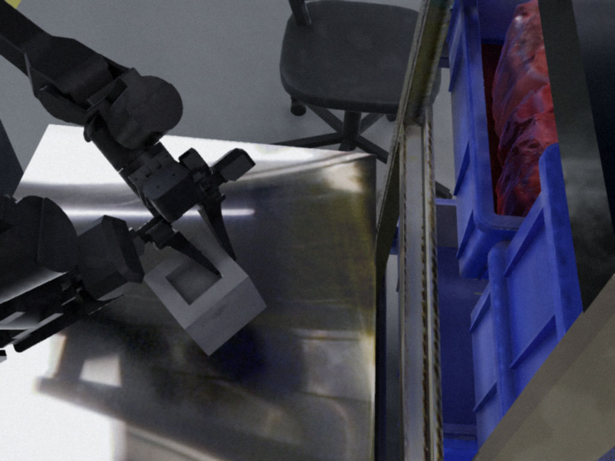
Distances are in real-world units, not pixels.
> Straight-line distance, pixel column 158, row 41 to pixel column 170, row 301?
Roughly 191.6 cm in a straight line.
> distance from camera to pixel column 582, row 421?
30.9 cm, roughly.
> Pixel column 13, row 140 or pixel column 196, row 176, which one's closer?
Pixel column 196, row 176, it seems.
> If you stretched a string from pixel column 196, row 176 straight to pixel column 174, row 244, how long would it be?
Estimated: 9.3 cm.
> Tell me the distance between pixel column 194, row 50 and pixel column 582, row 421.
Approximately 230.6 cm.
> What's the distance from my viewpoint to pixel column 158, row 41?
244.0 cm from the camera.
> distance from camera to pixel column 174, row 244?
About 71.2 cm.
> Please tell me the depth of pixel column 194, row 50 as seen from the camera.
About 242.1 cm from the camera.
